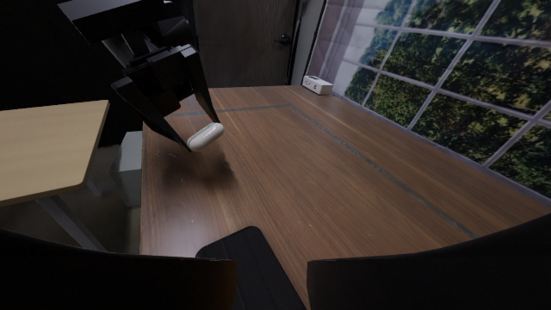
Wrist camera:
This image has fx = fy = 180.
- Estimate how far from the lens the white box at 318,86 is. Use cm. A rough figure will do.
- Looks like 81 cm.
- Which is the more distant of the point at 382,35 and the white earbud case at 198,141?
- The point at 382,35 sits farther back.
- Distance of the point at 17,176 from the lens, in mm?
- 592 mm from the camera.
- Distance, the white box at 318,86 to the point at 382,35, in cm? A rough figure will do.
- 27 cm
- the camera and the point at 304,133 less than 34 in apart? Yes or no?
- Yes
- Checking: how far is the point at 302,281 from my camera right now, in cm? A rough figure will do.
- Roughly 23 cm from the viewpoint.
